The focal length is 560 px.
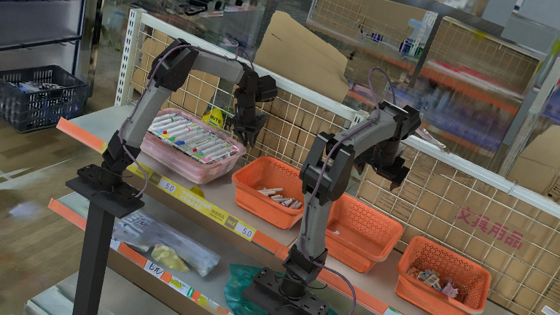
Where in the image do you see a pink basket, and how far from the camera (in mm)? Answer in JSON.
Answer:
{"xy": [153, 148], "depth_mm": 1849}

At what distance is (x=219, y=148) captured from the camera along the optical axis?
1.89 metres

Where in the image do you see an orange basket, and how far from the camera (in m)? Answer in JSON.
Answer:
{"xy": [461, 270], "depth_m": 1.704}

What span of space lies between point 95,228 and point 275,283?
583 millimetres

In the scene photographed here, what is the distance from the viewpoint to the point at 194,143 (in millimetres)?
1867

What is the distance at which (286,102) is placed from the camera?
187.0 centimetres

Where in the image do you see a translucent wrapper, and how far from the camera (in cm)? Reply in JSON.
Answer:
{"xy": [430, 138], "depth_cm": 169.9}

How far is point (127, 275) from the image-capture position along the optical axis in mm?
2460

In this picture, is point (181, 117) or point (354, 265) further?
point (181, 117)

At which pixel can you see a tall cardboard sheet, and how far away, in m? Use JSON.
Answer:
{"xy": [294, 48], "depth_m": 1.802}

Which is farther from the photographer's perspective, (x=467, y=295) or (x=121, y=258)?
(x=121, y=258)

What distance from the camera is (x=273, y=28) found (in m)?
1.82

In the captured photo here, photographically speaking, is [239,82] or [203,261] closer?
[239,82]

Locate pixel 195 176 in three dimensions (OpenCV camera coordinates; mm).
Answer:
(-271, 59, 1790)

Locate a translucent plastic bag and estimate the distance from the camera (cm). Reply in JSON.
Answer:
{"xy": [140, 238], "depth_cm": 194.6}

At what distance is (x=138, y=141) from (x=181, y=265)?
547mm

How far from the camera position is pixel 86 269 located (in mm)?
1732

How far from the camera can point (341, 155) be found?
117.6cm

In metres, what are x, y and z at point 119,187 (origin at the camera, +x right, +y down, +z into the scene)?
(-0.462, 0.087, 1.617)

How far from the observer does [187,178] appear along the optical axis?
1.81 metres

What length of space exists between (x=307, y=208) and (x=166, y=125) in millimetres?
794

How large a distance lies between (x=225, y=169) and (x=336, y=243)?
1.575 ft
